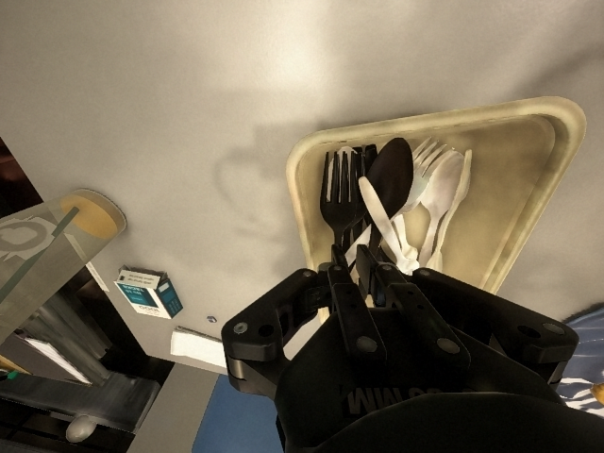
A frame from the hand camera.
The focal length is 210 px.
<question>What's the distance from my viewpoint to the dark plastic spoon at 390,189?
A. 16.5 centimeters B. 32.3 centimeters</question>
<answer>A. 16.5 centimeters</answer>
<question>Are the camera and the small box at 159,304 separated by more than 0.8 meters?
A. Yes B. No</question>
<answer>B. No</answer>
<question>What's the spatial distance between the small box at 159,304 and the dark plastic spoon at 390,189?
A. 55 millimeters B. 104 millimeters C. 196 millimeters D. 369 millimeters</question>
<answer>D. 369 millimeters</answer>
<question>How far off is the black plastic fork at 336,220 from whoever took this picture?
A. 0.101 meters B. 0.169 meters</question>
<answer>B. 0.169 meters</answer>
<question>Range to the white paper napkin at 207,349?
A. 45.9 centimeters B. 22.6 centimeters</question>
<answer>A. 45.9 centimeters</answer>
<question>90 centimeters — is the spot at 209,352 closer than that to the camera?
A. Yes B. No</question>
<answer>A. Yes</answer>
